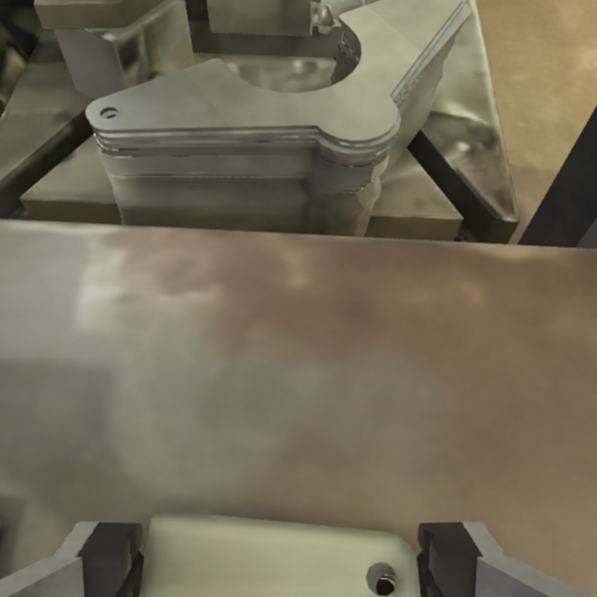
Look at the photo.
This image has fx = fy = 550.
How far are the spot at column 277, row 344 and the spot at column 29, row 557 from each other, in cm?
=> 11.0cm
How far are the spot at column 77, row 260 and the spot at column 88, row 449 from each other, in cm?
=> 8.5cm
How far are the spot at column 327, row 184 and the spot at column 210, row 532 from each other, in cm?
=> 16.4cm
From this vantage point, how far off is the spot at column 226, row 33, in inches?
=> 14.6in
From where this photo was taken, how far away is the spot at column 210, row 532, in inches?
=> 5.3in
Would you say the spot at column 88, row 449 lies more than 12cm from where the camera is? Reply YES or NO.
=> YES
